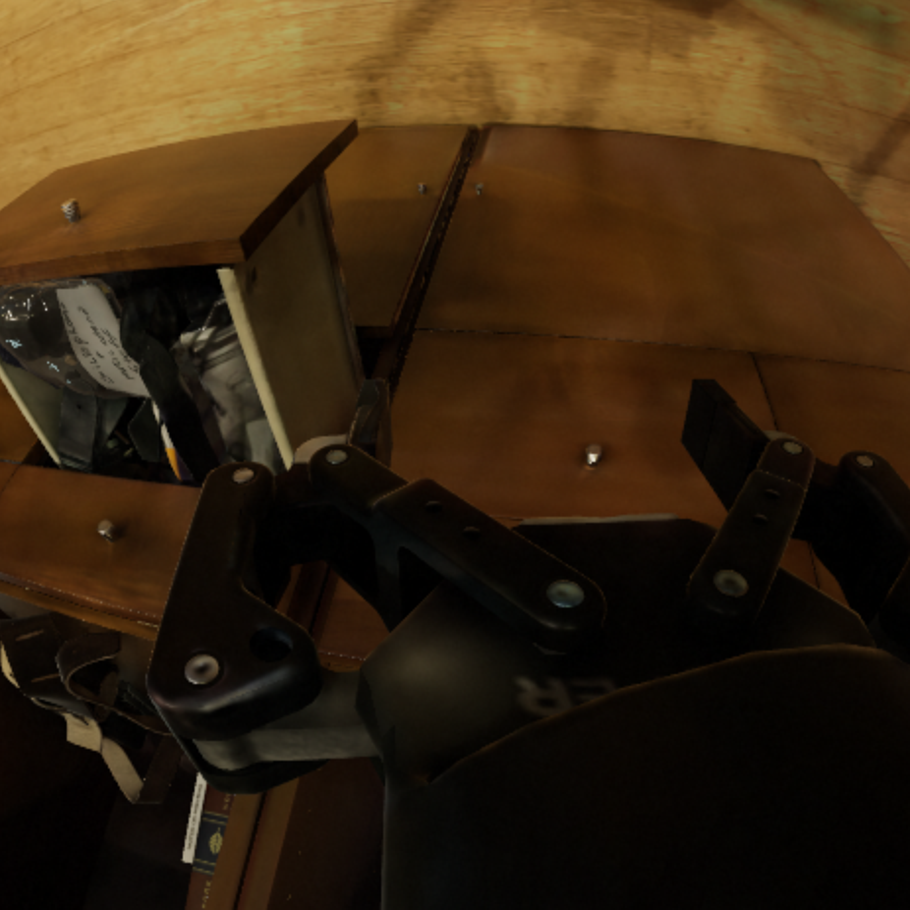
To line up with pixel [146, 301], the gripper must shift left.
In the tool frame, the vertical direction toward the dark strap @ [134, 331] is down.
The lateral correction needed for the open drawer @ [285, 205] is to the left.
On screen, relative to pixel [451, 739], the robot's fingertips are higher.
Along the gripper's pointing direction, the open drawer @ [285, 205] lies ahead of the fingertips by 21.1 cm.
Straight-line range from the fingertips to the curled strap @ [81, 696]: 44.0 cm.
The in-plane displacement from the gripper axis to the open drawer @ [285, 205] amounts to 12.2 cm left and 2.7 cm up.
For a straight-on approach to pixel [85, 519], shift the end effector 33.7 cm left and 21.5 cm down.
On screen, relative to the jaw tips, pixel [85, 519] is lower.
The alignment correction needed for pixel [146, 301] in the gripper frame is 25.6 cm left and 4.4 cm down.
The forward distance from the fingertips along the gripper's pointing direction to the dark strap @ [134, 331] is 24.3 cm.
